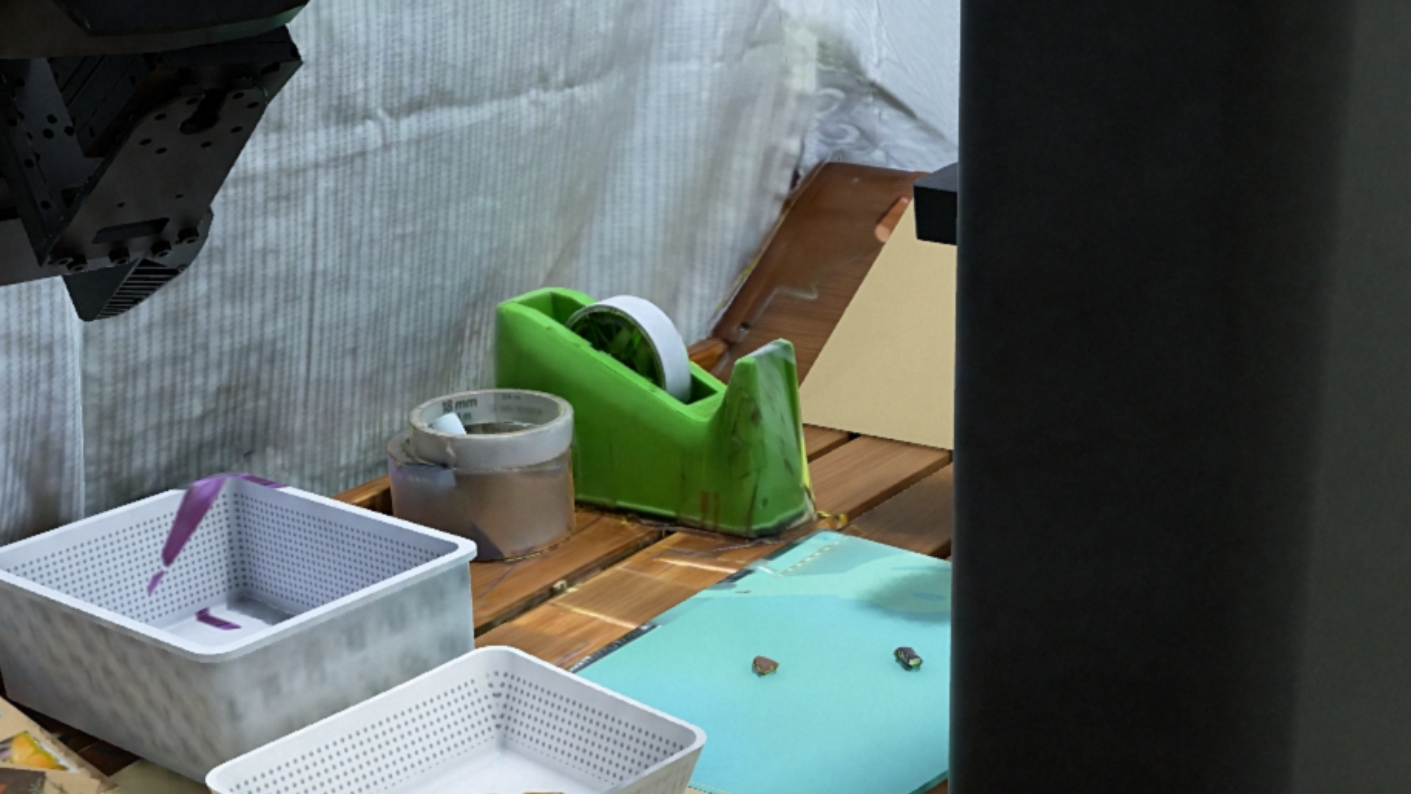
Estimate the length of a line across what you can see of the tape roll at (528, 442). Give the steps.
True size ≈ 9.0 cm
Edge pixels: (409, 429), (574, 429)
Size in pixels = 574 − 409 = 165 px
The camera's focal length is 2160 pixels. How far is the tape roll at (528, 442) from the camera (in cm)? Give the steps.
Depth = focal length × true size ÷ size in pixels = 2160 × 9.0 ÷ 165 = 117.8 cm
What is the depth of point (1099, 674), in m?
0.75
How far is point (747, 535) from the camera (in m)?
1.20
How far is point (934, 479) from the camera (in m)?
1.30
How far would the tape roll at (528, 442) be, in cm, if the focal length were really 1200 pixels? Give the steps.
Depth = focal length × true size ÷ size in pixels = 1200 × 9.0 ÷ 165 = 65.5 cm
